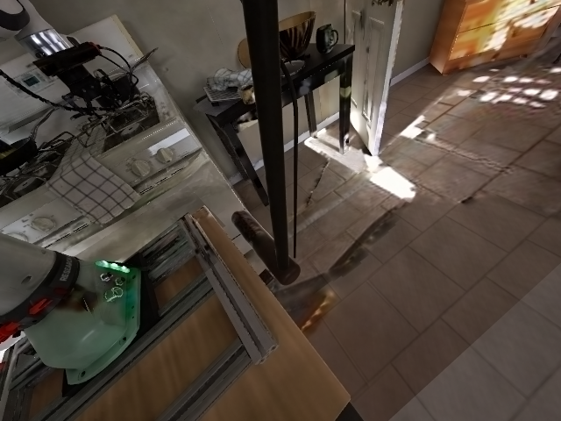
### Can you tell me whether the grate at 119,110 or the spot at 131,283 is closer to the camera?
the spot at 131,283

### Can you tell me whether the spot at 188,391 or the spot at 498,374 is closer to the camera?
the spot at 188,391

### Can you tell me whether the frying pan at 11,160 or the spot at 208,94 is closer to the camera?
the frying pan at 11,160

### Can you tell me whether the spot at 252,143 or the spot at 68,90 is closer to the camera?
the spot at 68,90

